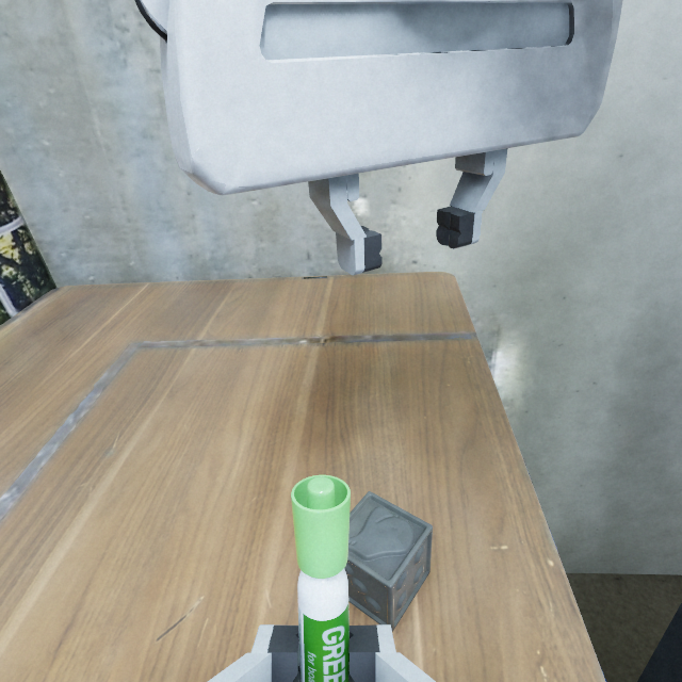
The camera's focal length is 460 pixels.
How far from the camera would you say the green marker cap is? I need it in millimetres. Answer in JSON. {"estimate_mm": 129}
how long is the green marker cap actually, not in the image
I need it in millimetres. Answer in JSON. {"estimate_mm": 29}
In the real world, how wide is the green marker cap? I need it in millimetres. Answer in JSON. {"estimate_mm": 16}
